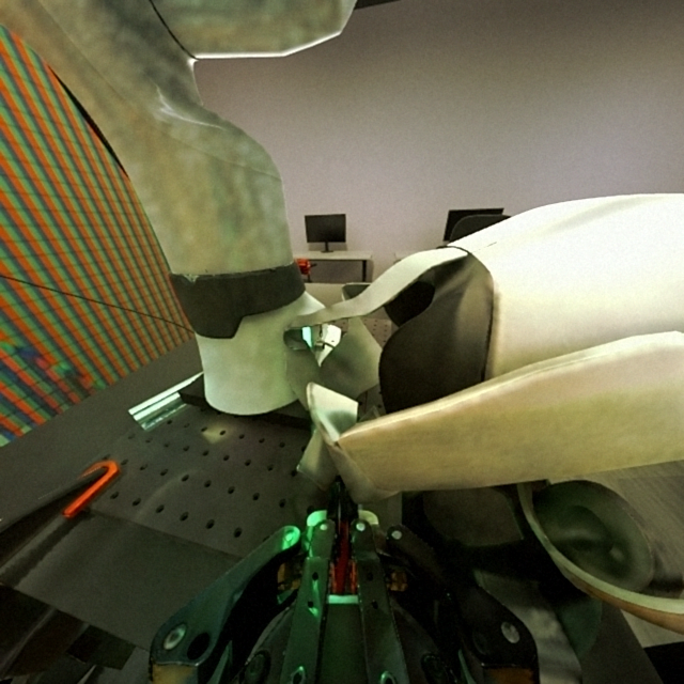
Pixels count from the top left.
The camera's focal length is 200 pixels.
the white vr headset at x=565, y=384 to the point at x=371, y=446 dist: 56 mm
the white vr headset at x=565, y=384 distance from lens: 51 mm
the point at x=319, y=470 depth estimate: 152 mm
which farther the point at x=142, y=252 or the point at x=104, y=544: the point at x=142, y=252
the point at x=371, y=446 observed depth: 71 mm
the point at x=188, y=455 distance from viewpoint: 217 mm
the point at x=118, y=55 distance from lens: 109 mm
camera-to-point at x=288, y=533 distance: 108 mm
